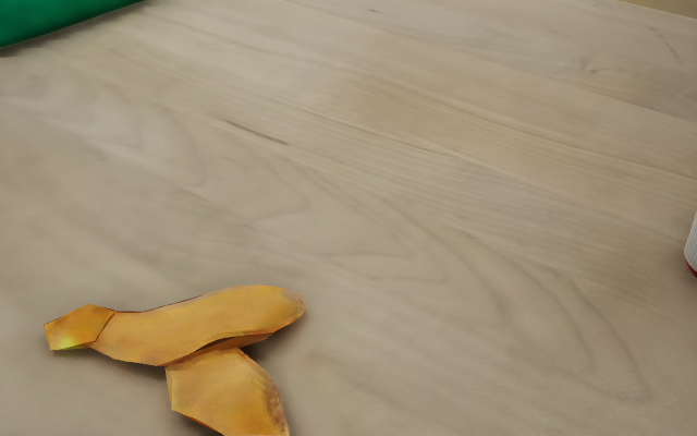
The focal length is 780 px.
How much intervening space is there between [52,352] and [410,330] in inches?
4.66

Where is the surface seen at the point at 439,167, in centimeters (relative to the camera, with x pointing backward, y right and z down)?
(-33.4, 3.9, -2.2)

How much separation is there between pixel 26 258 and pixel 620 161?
24.3 centimetres

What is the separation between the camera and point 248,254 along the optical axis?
294 mm

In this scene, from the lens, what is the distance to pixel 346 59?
1.348 feet

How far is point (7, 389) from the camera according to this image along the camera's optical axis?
24.7 centimetres

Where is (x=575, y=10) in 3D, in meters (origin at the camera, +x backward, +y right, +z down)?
(-0.450, 0.130, -0.119)

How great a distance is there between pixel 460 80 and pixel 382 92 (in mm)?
40

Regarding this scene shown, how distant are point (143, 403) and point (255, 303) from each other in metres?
0.049

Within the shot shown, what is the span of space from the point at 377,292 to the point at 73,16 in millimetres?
274

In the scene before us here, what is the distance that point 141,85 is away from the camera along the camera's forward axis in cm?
39.5

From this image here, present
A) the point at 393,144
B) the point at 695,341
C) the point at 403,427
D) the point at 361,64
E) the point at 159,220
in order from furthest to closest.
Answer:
the point at 361,64 → the point at 393,144 → the point at 159,220 → the point at 695,341 → the point at 403,427

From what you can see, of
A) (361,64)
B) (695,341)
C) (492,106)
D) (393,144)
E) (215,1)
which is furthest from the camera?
(215,1)

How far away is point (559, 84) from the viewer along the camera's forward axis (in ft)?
1.264

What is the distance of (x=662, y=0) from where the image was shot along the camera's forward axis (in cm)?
71.1

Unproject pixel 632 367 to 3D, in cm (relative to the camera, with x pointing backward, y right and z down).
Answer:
(-24.8, 9.0, 4.7)

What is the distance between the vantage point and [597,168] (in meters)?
0.331

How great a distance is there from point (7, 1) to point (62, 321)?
23.4 centimetres

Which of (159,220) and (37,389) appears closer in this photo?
(37,389)

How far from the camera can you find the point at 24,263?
293mm

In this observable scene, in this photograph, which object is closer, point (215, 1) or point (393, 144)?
point (393, 144)

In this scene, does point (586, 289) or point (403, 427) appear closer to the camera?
point (403, 427)

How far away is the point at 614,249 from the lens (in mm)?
291
